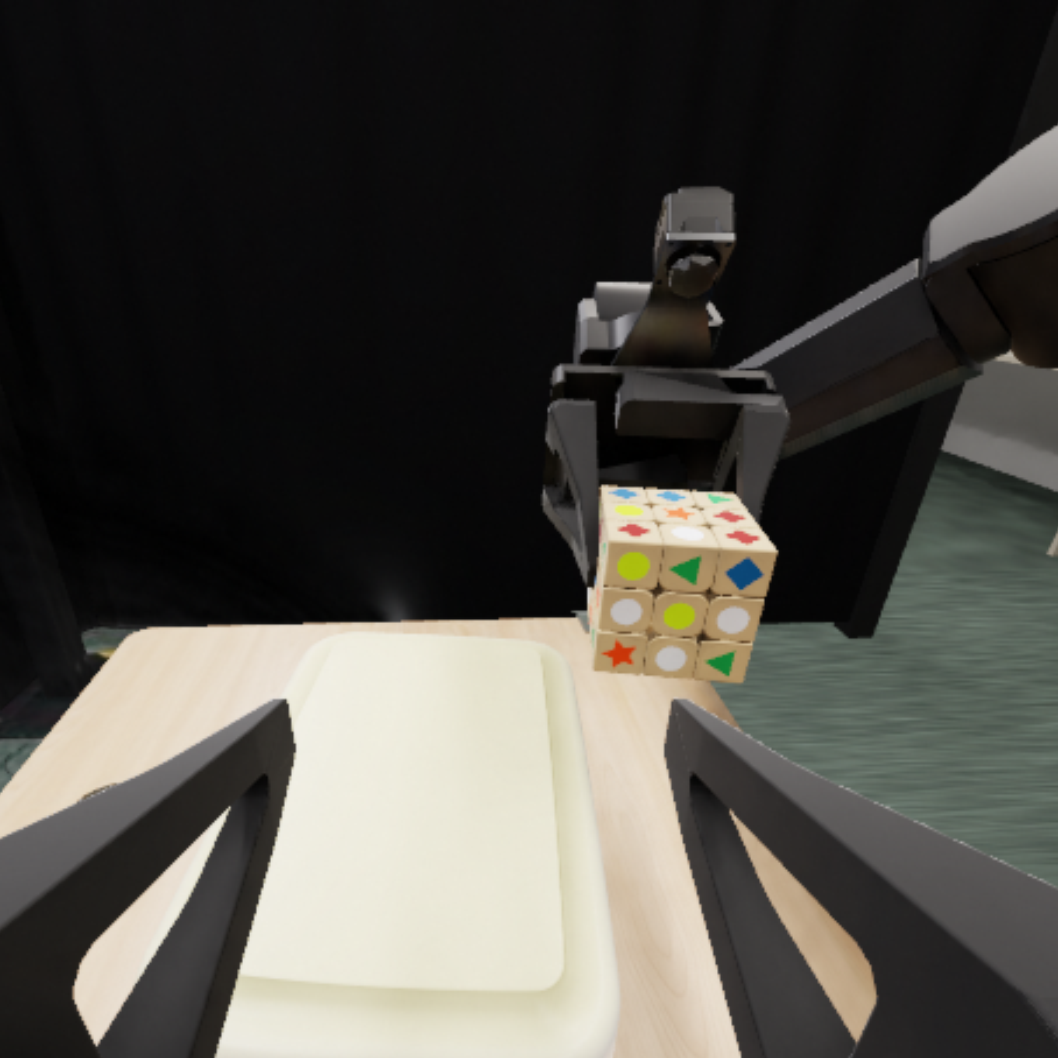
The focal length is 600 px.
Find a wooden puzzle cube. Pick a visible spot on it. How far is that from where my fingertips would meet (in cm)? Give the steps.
Where the fingertips would meet: pixel (479, 725), depth ≈ 12.1 cm
Wooden puzzle cube: pixel (683, 576), depth ≈ 21.1 cm
Forward = object depth − fingertip depth = 21.1 − 12.1 = 9.0 cm
Right of the fingertips ≈ 7.1 cm
Down from the fingertips ≈ -2.7 cm
Straight-line distance = √(forward² + right² + down²) = √(9.0² + 7.1² + (-2.7)²) = 11.8 cm
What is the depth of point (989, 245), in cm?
35.6
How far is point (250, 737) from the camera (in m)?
0.100
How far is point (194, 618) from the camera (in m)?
1.733
